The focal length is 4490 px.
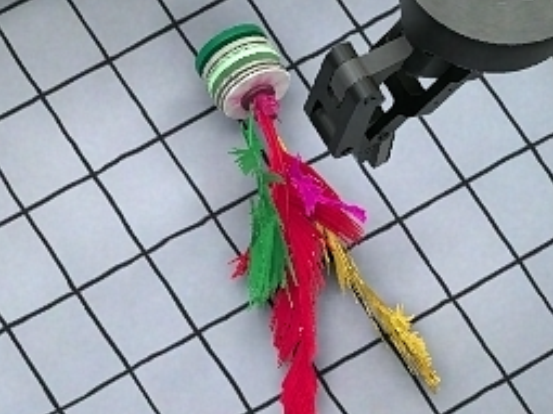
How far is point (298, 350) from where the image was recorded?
2130 millimetres

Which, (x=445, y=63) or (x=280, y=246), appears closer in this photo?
(x=445, y=63)

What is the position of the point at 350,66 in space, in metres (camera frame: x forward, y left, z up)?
(1.764, -0.029, 0.055)

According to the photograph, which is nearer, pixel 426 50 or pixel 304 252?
pixel 426 50

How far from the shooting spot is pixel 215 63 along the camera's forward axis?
85.08 inches

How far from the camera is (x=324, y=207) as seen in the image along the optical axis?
6.984 feet

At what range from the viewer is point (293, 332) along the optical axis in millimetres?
2134

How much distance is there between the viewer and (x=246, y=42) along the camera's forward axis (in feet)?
7.08

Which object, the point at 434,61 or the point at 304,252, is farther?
the point at 304,252

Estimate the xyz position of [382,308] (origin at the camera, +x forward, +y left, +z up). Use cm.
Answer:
(212.4, -5.0, -4.8)

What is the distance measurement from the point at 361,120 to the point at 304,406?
0.37m

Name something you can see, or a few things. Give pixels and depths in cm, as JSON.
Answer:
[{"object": "feathered shuttlecock", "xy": [246, 66], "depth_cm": 215.2}]

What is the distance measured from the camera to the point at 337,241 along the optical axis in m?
2.13

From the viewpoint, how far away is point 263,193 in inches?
84.12

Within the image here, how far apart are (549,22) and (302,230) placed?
461mm

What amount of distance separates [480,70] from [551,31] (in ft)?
0.18

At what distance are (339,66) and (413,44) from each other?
3.0 cm

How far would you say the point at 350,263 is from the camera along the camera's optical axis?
2.13 meters
